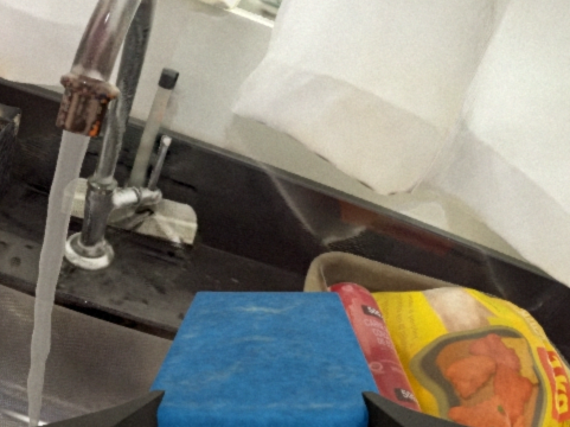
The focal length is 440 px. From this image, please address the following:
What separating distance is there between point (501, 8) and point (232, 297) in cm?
27.5

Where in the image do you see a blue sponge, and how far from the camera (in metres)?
[261, 394], 0.126 metres

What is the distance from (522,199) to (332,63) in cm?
25.4

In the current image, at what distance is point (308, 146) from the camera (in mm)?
286

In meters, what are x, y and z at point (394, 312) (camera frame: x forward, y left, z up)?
(0.411, -0.106, -0.096)

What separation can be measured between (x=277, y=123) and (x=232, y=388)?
0.706 feet

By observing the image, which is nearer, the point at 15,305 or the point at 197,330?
the point at 197,330

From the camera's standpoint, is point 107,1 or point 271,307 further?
point 271,307

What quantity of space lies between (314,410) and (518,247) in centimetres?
36.9

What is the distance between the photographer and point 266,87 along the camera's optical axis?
34.2 cm

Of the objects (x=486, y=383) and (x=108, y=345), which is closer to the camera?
(x=486, y=383)

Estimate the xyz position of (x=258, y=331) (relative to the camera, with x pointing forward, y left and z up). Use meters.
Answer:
(0.172, 0.010, -0.047)

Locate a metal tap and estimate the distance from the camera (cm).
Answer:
(133, 25), 22.4 cm

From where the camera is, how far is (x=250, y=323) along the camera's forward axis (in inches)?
7.10

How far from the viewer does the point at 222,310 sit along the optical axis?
0.194 m

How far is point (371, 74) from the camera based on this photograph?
27.7cm

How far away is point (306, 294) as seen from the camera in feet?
0.707

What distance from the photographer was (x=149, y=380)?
0.371 m

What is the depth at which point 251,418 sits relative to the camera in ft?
0.378
